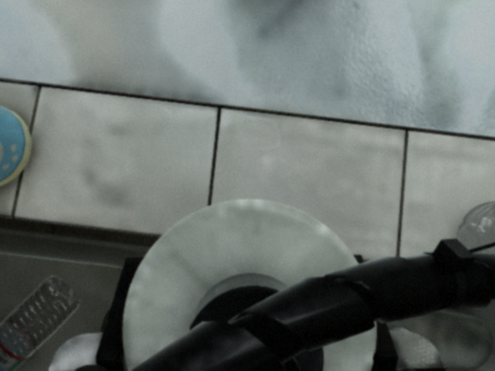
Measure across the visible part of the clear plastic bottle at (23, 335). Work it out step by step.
Physical span ≈ 6.2 cm
Edges: (5, 317), (37, 349)
Span in the image = sqrt((37 - 5)^2 + (349 - 317)^2) = 45 px
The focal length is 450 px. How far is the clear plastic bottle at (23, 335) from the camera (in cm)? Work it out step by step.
Distance = focal length * physical span / span in the image = 450 * 6.2 / 45 = 62.0 cm
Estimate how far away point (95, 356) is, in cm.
11.2
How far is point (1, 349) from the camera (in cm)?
60.4
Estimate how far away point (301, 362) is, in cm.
8.7
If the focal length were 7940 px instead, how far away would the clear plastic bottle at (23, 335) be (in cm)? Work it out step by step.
Distance = focal length * physical span / span in the image = 7940 * 6.2 / 45 = 1094.0 cm
